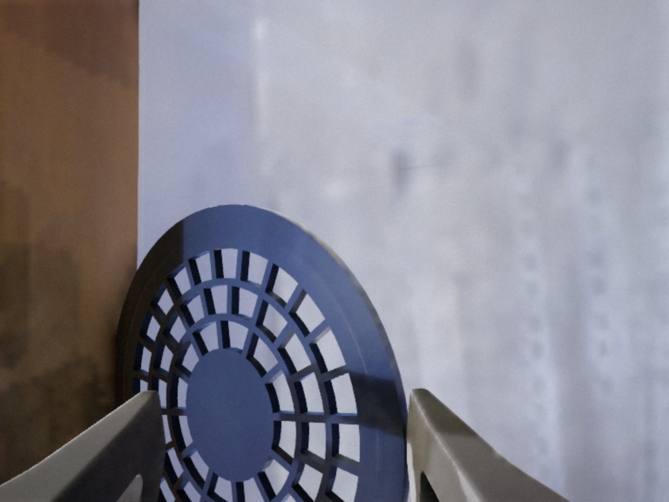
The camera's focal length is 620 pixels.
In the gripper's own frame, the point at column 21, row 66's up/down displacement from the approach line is 5 centimeters up.
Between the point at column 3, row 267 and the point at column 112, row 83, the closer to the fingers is the point at column 3, row 267.
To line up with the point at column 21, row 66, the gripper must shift left.
